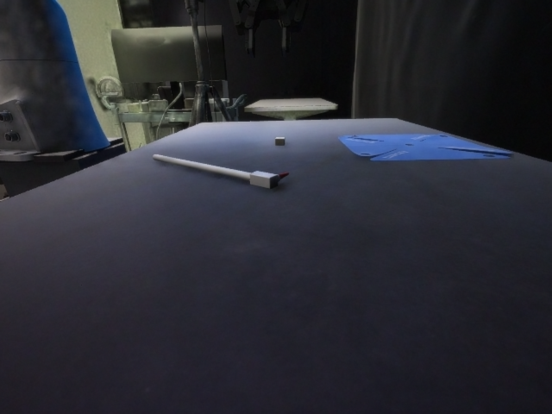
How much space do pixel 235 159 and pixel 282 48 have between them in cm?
20.2

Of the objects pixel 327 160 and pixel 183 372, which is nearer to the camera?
pixel 183 372

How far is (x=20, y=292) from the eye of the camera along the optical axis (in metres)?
0.146

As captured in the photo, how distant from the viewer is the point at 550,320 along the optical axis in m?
0.120

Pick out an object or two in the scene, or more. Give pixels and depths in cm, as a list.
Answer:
- desk [272, 107]: 178.8 cm
- light stand [202, 115]: 98.6 cm
- blue square mat [388, 144]: 47.8 cm
- white stick [270, 178]: 27.9 cm

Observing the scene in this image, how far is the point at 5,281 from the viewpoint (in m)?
0.155

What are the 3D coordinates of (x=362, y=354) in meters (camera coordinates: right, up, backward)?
(0.033, -0.056, -0.107)

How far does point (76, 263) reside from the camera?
0.557 ft

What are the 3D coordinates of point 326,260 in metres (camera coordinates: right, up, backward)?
(0.030, -0.031, -0.166)

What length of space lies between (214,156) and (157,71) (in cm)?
142.2

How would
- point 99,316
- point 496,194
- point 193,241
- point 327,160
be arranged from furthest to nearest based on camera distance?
point 327,160
point 496,194
point 193,241
point 99,316

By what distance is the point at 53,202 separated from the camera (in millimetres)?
268

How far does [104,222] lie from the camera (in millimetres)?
223

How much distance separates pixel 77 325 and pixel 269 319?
0.277ft

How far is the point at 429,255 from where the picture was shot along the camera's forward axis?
6.58 inches

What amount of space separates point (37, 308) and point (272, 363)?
0.117 m

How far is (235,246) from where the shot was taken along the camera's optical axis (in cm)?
18.3

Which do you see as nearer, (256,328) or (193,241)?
(256,328)
